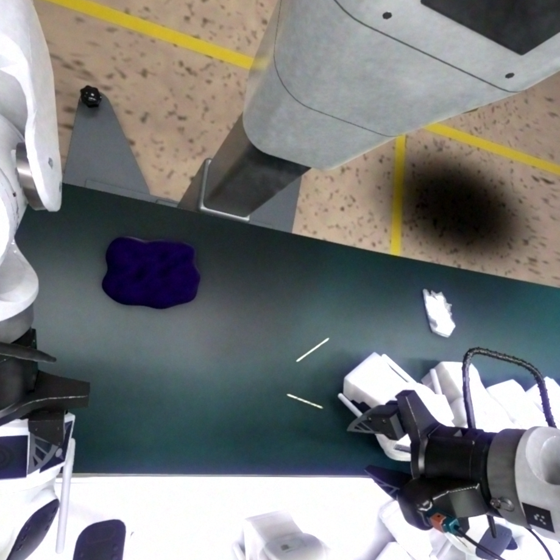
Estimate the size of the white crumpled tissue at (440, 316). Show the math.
Actual span ≈ 8.9 cm
Edge pixels: (436, 293), (444, 336)
Span in pixels = √((444 - 436)² + (336 - 293)²) = 44 px
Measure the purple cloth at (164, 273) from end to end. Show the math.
Actual span ≈ 14.3 cm
Edge pixels: (107, 267), (200, 278)
Span in pixels = √((200 - 107)² + (278 - 267)²) = 94 px
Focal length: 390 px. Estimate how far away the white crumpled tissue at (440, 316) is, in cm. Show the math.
Depth = focal length × actual span / span in pixels = 390 × 8.9 / 44 = 78.9 cm
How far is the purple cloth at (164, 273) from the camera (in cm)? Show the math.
Depth = focal length × actual span / span in pixels = 390 × 14.3 / 94 = 59.3 cm
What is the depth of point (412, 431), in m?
0.380
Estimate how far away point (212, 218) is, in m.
0.652
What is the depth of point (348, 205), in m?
1.633
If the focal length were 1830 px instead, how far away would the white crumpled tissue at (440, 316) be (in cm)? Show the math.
Depth = focal length × actual span / span in pixels = 1830 × 8.9 / 44 = 370.2 cm
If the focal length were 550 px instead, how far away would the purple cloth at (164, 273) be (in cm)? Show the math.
Depth = focal length × actual span / span in pixels = 550 × 14.3 / 94 = 83.7 cm
